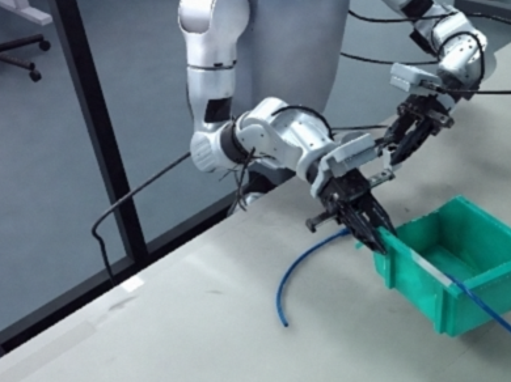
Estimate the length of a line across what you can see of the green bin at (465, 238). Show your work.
Actual span ≈ 13.5 cm
Edge pixels: (420, 309), (484, 210)
Span in the image = sqrt((484 - 420)^2 + (309 - 210)^2) = 118 px
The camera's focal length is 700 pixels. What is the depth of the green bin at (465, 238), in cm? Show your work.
Depth = focal length * actual span / span in the image = 700 * 13.5 / 118 = 80.1 cm
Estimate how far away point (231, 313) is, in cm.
88.3
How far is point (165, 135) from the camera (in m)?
2.82
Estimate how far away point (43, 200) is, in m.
2.57
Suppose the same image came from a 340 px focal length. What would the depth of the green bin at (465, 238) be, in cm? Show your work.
Depth = focal length * actual span / span in the image = 340 * 13.5 / 118 = 38.9 cm
